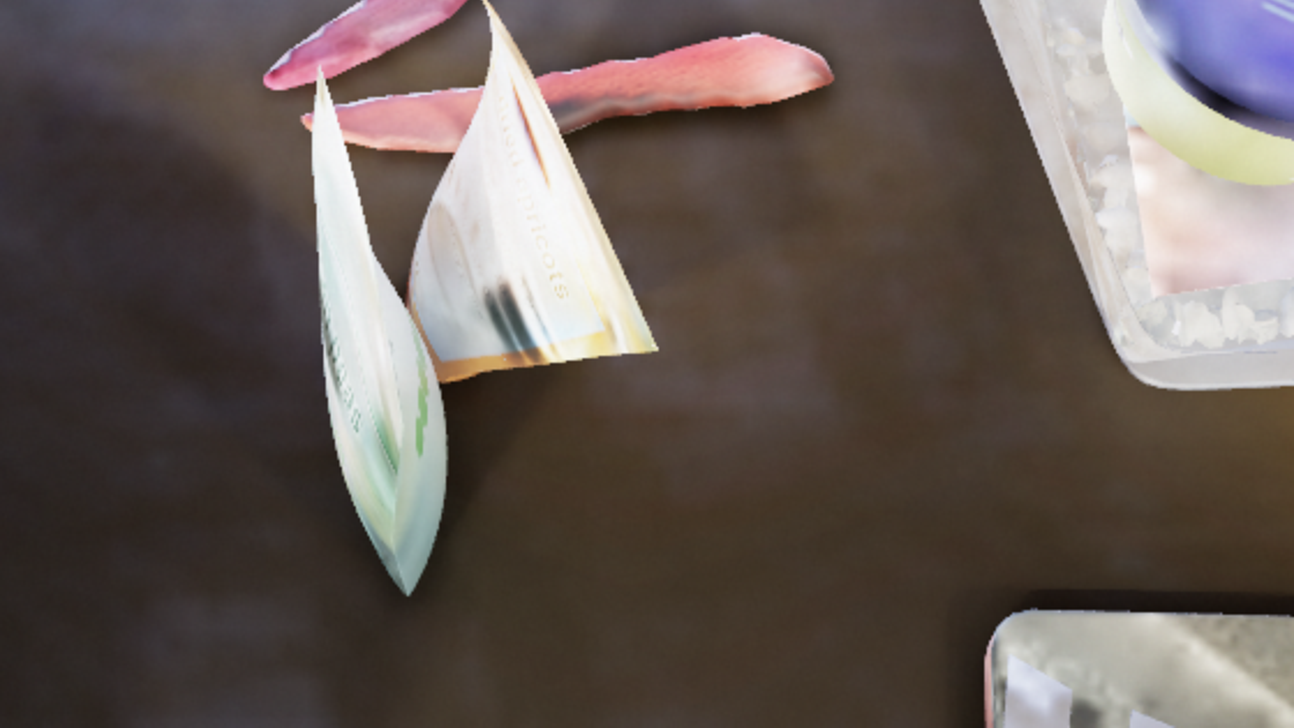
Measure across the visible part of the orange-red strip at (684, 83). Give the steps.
True span ≈ 2.1 cm
Edges: (679, 48), (688, 110)
Span in the image = √((688 - 679)² + (110 - 48)²) = 63 px
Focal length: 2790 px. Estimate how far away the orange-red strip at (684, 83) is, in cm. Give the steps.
Depth = focal length × true span / span in the image = 2790 × 2.1 / 63 = 93.0 cm
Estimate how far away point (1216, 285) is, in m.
0.813
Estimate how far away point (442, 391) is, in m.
0.874
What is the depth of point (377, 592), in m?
0.851
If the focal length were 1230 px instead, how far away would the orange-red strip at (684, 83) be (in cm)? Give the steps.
Depth = focal length × true span / span in the image = 1230 × 2.1 / 63 = 41.0 cm
